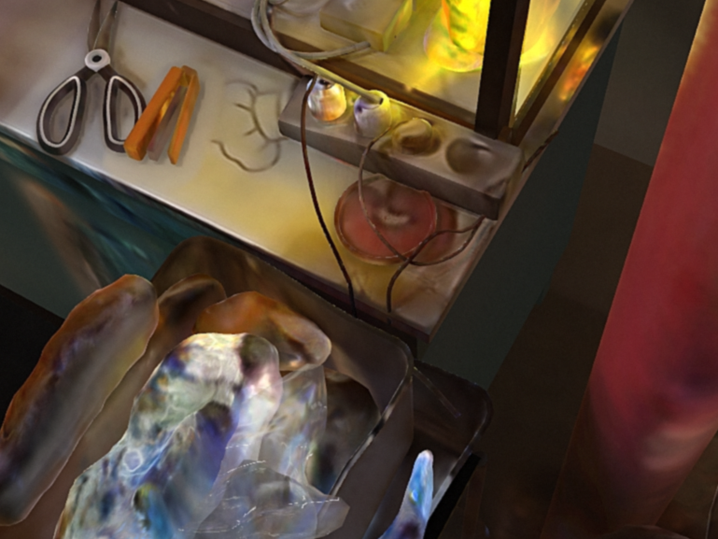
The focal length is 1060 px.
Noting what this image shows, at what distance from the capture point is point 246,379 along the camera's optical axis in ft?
2.340

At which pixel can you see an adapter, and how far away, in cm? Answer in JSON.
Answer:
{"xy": [355, 8], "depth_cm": 93.4}

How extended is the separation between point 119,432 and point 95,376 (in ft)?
0.236

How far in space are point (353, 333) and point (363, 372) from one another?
54 millimetres

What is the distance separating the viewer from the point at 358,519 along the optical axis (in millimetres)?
795

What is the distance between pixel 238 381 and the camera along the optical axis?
707 millimetres

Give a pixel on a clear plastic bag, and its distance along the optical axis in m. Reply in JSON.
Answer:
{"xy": [282, 499], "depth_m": 0.636}

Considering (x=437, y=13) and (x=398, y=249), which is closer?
(x=398, y=249)

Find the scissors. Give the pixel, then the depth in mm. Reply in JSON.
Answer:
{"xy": [75, 82], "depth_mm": 983}

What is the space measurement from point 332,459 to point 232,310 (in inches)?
5.25

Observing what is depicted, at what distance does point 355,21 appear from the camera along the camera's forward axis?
0.928 m

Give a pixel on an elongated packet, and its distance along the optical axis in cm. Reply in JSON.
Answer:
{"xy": [122, 328], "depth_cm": 71.5}

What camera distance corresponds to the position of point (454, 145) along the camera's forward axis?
0.890 m

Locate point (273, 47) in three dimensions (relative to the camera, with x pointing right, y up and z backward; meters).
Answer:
(-0.077, 0.198, -0.946)

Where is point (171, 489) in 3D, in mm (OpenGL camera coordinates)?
(-114, -134, -640)

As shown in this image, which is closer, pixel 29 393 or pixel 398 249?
pixel 29 393

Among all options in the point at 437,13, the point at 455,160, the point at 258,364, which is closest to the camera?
the point at 258,364

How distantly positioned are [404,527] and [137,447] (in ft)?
0.634

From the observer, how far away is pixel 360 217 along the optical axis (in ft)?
2.966

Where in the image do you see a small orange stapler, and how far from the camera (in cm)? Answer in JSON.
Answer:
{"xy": [162, 122], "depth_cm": 94.5}

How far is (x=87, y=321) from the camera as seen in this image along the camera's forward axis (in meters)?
0.699

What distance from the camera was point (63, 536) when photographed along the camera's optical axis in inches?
26.24
